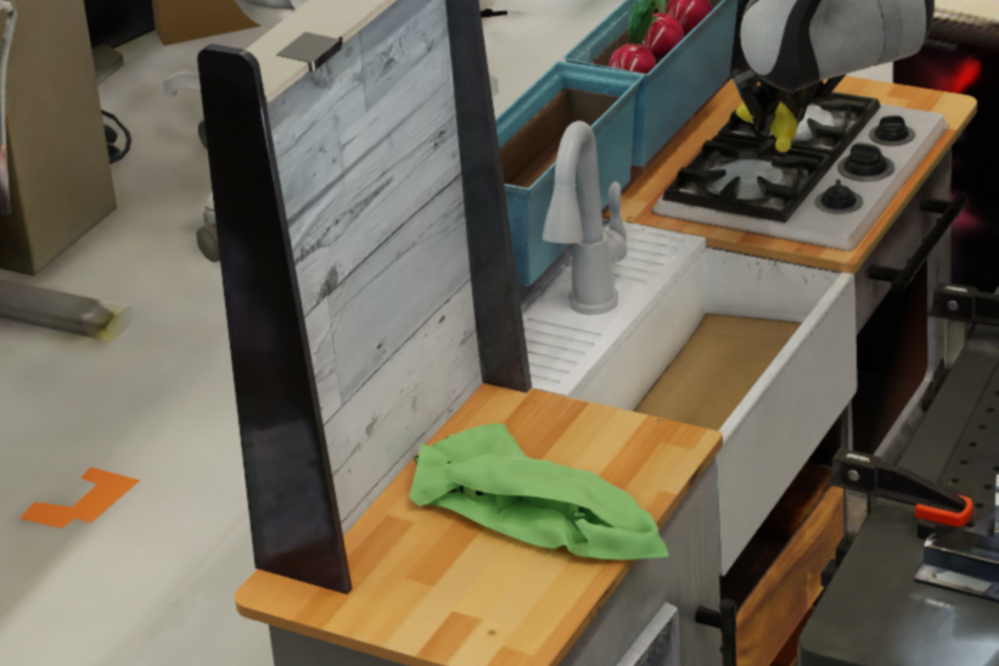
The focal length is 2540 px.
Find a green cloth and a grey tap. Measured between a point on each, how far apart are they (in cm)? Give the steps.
Green cloth: at (497, 465), depth: about 223.6 cm
Grey tap: at (572, 156), depth: about 238.7 cm
Gap in the image plane: about 28.7 cm
Depth gap = 238.7 - 223.6 = 15.1 cm
Distance = sqrt(gap in the image plane^2 + depth gap^2) = sqrt(28.7^2 + 15.1^2) = 32.4 cm
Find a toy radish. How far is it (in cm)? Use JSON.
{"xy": [641, 23], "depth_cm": 270.1}
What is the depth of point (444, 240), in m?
2.323
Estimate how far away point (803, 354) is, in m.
2.485
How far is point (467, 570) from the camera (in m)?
2.181
